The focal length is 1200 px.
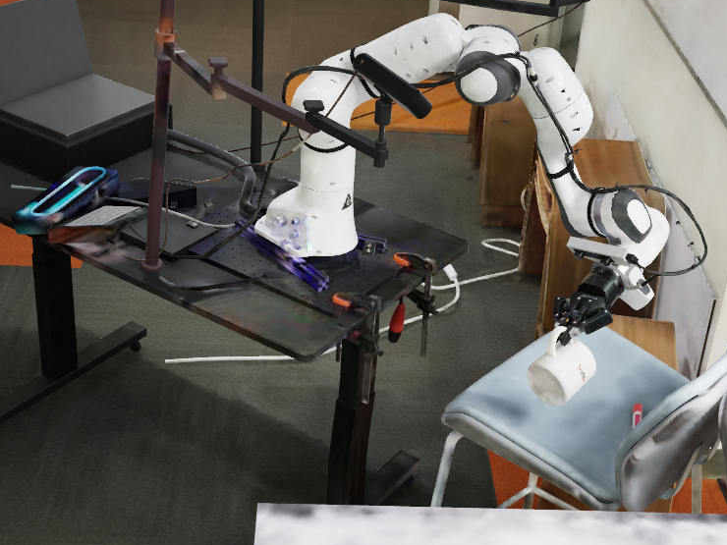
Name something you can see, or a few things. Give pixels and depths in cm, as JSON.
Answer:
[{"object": "white mug", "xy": [572, 368], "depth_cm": 225.7}, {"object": "laptop", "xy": [27, 42], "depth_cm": 294.2}]

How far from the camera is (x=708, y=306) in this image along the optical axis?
3.016 meters

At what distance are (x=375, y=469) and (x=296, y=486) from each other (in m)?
0.218

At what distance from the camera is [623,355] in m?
2.547

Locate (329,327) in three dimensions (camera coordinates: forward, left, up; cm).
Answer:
(235.9, 6.6, -10.7)

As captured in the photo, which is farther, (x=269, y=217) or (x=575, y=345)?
(x=269, y=217)

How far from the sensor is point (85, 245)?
2.577 metres

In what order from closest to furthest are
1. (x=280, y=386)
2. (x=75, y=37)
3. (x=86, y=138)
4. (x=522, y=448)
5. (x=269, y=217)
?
(x=522, y=448)
(x=269, y=217)
(x=86, y=138)
(x=75, y=37)
(x=280, y=386)

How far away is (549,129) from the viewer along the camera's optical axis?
2.246 metres

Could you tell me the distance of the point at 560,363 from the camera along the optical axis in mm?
2254

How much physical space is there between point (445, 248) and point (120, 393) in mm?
1184

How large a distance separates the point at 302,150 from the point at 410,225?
422 millimetres

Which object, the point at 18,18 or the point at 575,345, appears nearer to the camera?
the point at 575,345

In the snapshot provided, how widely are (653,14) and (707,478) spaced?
146.7cm

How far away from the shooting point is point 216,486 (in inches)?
120.71

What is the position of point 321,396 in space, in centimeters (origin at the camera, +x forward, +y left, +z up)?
(342.0, 11.8, -35.0)

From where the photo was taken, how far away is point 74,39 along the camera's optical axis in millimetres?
3055

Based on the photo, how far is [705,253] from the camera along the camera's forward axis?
89.19 inches
